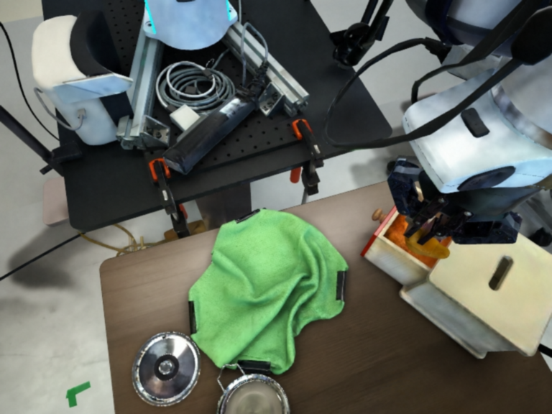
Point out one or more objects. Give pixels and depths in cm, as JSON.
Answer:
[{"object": "silver metal pot", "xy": [266, 397], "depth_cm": 47.5}, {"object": "silver pot lid", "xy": [173, 353], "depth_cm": 49.1}, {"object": "green cloth", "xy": [259, 319], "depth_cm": 49.3}, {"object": "long black bar", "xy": [221, 118], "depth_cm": 56.7}, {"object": "cream-white curved block", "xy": [75, 62], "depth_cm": 50.3}, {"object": "wooden box", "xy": [512, 307], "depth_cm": 43.4}]

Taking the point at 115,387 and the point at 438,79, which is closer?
the point at 115,387

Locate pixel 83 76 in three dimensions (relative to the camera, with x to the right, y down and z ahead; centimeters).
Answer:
(-28.4, -19.2, 49.0)

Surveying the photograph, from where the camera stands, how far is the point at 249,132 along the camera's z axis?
24.38 inches

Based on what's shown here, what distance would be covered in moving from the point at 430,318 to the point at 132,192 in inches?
20.83

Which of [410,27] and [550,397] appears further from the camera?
[410,27]

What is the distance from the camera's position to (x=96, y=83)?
48.6cm

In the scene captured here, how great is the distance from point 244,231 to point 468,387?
0.416 meters

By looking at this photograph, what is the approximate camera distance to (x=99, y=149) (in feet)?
1.984

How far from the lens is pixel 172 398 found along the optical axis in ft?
1.539

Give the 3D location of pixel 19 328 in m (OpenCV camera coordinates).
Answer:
(-0.877, 0.417, 1.141)

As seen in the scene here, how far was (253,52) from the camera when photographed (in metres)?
0.653

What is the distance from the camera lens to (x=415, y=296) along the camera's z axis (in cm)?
52.1

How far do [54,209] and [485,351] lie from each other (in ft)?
4.722

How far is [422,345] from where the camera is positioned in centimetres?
51.5

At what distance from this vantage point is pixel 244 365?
48.4cm

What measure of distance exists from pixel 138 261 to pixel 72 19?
1.338ft

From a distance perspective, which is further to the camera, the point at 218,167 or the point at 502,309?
the point at 218,167
